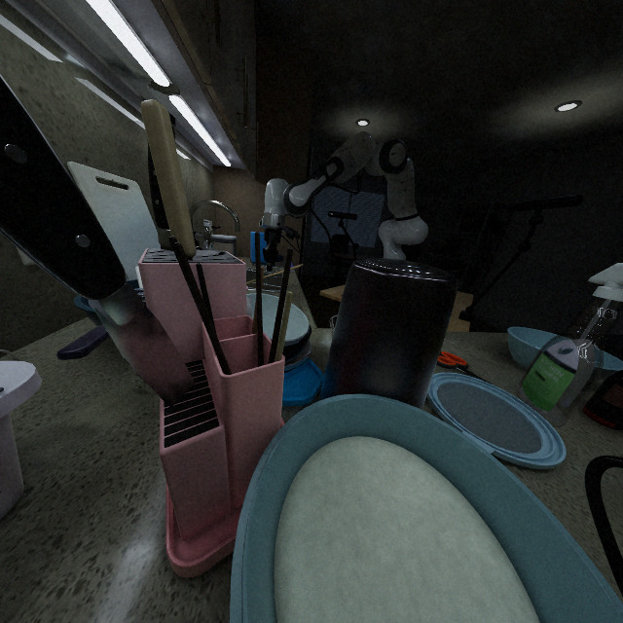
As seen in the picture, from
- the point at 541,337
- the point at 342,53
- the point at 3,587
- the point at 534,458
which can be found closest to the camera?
the point at 3,587

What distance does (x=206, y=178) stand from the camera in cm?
134.9

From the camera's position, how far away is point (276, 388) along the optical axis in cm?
16.8

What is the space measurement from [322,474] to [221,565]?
10.8cm

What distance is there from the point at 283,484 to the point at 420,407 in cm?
19.1

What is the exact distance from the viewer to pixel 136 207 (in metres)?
0.656

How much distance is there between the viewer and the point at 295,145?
58.53 inches

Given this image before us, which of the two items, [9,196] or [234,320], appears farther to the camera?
[234,320]

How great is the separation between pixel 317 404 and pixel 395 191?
0.961 m

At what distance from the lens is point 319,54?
1559 millimetres

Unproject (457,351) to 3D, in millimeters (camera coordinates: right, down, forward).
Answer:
(407, 113, 563)

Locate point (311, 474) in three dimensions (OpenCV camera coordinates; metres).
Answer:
(0.000, 0.154, 0.191)

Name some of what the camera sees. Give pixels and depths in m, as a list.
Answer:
- black handled utensil [47, 211]: 0.071 m
- clear spray bottle [552, 382]: 0.341 m

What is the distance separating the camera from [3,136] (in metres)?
0.060

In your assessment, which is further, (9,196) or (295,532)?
(295,532)

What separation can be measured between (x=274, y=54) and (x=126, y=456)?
209.9 centimetres

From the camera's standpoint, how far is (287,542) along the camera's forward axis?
0.148 metres

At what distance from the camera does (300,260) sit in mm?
1852
